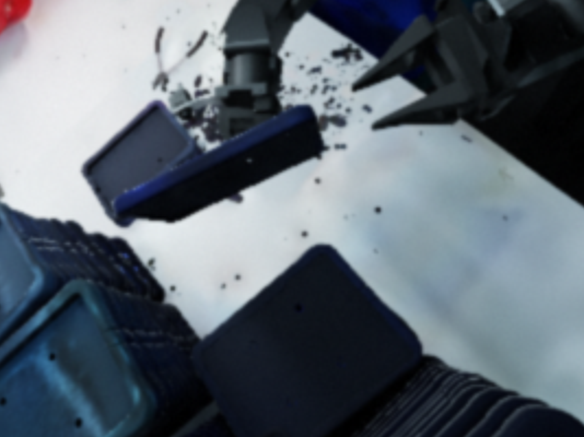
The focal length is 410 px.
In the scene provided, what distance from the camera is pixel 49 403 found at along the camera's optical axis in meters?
0.347

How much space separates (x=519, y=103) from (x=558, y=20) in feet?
2.750

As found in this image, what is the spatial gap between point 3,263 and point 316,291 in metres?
0.338

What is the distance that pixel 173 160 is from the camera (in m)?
0.679

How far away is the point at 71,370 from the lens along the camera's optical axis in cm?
35.2

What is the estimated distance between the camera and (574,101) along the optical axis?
0.930m

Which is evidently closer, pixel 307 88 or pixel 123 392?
pixel 123 392

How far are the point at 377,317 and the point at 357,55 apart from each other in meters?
0.447

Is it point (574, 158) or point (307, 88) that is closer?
point (307, 88)

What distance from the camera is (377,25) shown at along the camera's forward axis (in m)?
1.295

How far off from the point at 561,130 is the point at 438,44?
2.775 ft

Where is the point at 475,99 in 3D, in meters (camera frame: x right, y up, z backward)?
(0.139, 0.097, -0.357)

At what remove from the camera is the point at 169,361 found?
435mm

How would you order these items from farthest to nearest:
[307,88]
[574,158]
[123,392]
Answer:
[574,158]
[307,88]
[123,392]

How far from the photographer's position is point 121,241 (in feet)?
2.166

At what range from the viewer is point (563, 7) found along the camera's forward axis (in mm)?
363

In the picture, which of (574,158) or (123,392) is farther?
(574,158)

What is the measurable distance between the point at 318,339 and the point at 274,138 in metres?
0.219

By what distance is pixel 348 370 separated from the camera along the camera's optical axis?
1.431 ft

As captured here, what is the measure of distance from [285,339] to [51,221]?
337 millimetres

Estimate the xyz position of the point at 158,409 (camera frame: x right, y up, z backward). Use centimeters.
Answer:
(-11.2, -15.5, -33.6)

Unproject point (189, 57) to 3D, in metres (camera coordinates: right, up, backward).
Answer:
(-0.207, 0.318, -0.768)

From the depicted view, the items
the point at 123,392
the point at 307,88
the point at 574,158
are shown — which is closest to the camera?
the point at 123,392
